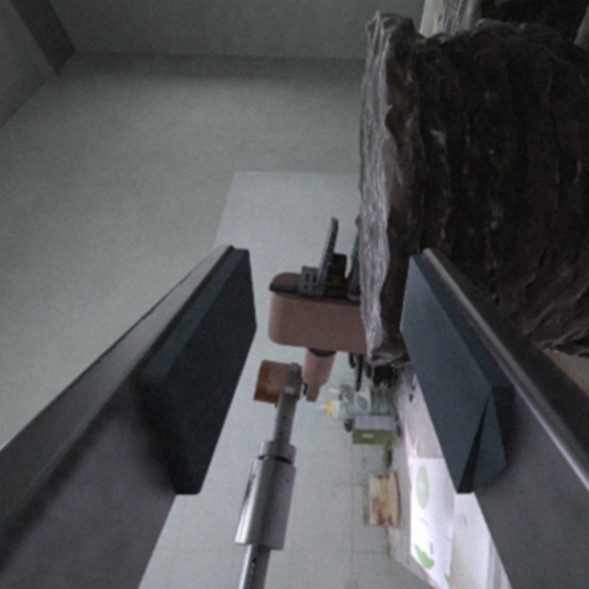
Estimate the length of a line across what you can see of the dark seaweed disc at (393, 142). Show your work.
Real size ≈ 14.9 cm
Edge pixels: (385, 363), (399, 14)
Apparent size = √((399 − 385)² + (363 − 14)²) = 349 px
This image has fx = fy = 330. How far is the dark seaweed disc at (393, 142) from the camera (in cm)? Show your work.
Depth = focal length × real size ÷ apparent size = 330 × 14.9 ÷ 349 = 14.1 cm
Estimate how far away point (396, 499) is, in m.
0.99
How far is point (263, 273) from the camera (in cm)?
177.7
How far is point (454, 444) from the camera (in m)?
0.05
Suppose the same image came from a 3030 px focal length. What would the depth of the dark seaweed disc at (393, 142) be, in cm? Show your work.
Depth = focal length × real size ÷ apparent size = 3030 × 14.9 ÷ 349 = 129.4 cm
